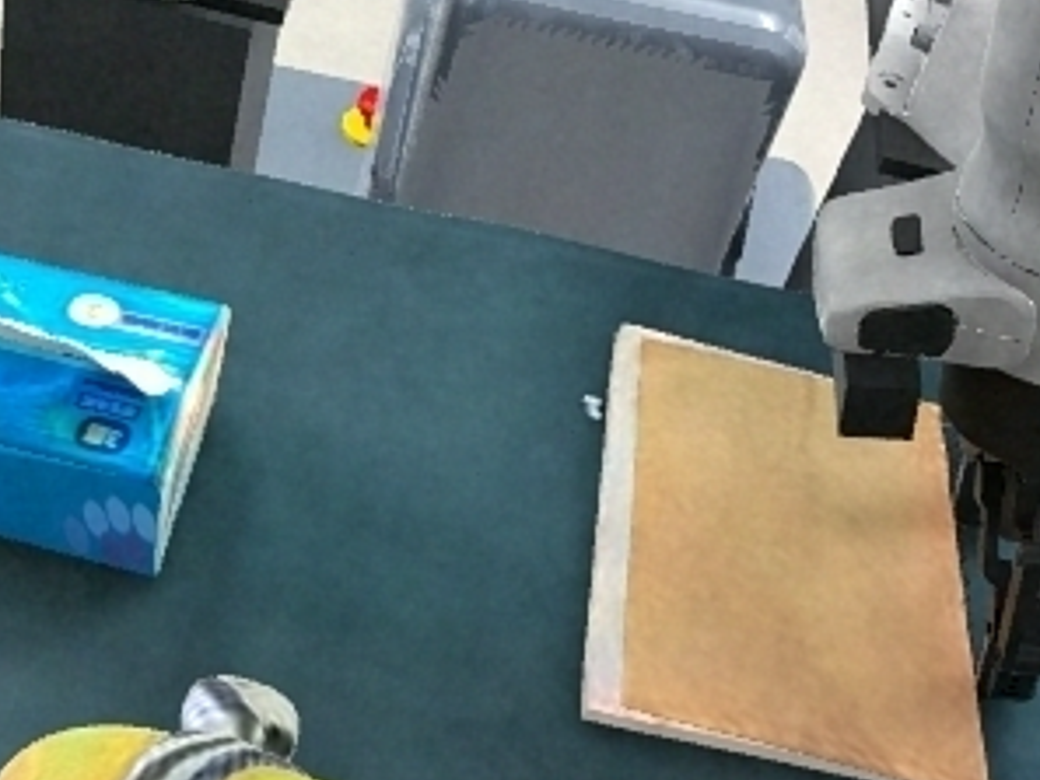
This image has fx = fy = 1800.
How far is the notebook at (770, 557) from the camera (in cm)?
73.7
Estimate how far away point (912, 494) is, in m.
0.776
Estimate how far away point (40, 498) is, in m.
0.675
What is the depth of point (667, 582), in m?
0.720
